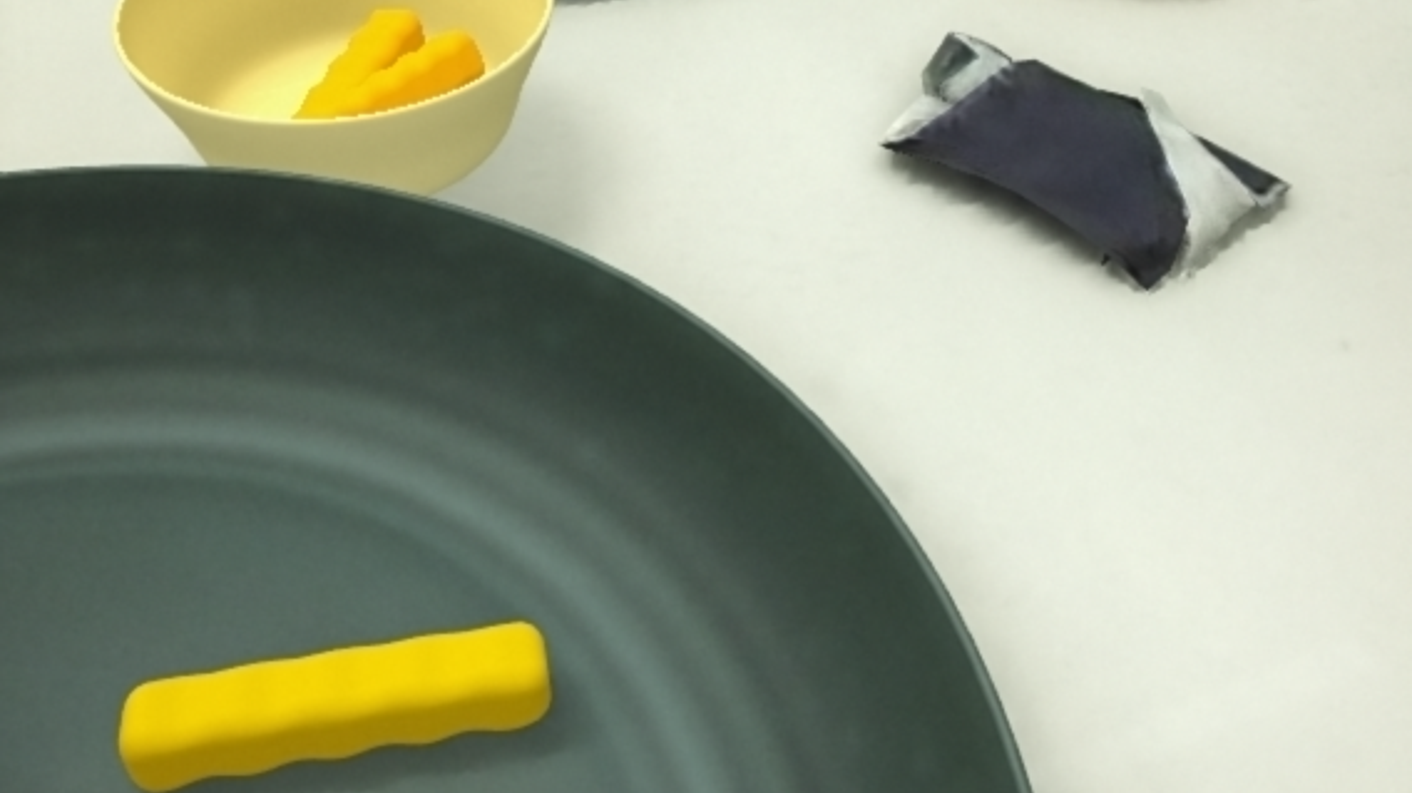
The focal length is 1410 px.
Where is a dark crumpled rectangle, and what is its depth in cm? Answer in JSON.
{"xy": [1132, 217], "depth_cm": 28.6}
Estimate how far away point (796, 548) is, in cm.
19.6
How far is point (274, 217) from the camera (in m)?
0.23
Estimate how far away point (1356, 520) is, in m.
0.24
